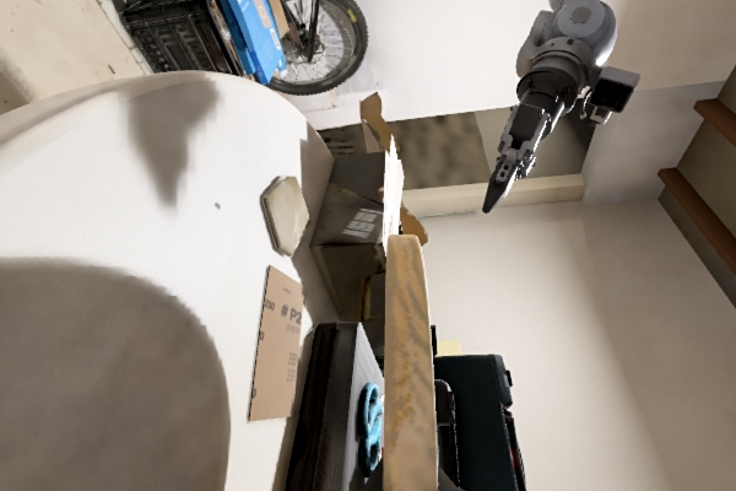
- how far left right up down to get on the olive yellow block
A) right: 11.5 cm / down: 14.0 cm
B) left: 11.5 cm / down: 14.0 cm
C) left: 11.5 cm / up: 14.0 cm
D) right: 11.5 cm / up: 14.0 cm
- C) left: 11.5 cm / up: 14.0 cm
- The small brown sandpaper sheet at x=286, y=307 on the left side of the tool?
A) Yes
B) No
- A) Yes
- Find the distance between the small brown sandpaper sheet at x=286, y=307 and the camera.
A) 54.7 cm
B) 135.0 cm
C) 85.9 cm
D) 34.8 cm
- D) 34.8 cm
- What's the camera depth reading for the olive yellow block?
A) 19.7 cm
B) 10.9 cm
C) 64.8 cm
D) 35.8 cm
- D) 35.8 cm
